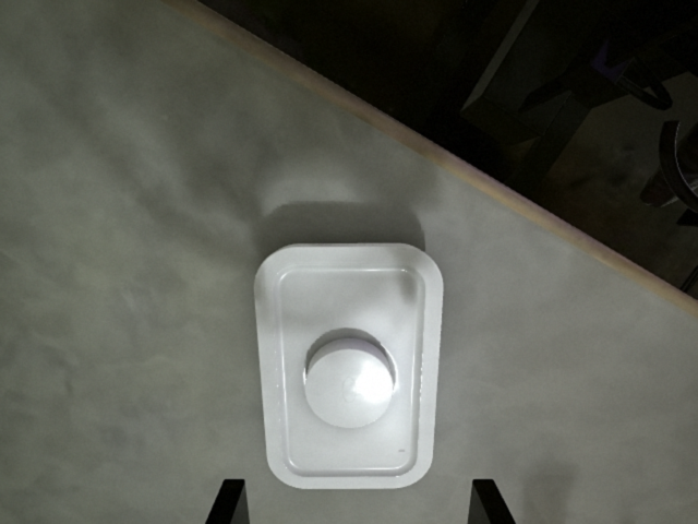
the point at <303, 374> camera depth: 17.1 cm
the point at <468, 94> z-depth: 85.6 cm
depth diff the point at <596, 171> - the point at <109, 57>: 73.7 cm
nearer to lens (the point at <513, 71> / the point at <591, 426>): The point at <591, 426>
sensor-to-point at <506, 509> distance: 8.3 cm
